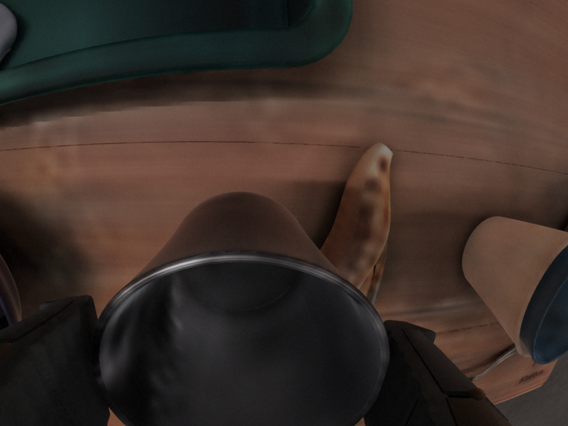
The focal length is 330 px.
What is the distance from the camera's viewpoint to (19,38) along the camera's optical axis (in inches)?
5.82

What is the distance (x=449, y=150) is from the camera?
0.217 m

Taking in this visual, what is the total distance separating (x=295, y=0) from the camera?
146 mm

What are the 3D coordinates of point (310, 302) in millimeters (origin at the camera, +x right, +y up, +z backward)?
(11, -35, -126)

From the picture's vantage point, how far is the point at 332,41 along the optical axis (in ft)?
0.373

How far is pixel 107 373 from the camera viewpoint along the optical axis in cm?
6.7

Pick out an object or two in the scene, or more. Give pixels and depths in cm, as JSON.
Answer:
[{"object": "half peeled toy banana", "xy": [368, 242], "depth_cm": 18.7}, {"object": "metal cup", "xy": [266, 339], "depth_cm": 12.8}]

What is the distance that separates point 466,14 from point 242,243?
0.249 metres

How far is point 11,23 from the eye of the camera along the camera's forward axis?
13.5cm

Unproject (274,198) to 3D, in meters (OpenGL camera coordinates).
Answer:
(-0.006, 0.009, -0.209)

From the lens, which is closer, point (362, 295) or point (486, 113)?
point (362, 295)

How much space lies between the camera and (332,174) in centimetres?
21.0

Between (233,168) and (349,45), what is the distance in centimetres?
10.9

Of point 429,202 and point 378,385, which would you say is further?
point 429,202

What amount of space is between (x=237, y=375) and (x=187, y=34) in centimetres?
12.9

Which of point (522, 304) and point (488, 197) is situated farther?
point (488, 197)

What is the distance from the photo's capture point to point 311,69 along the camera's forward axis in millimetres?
190

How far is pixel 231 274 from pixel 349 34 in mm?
162
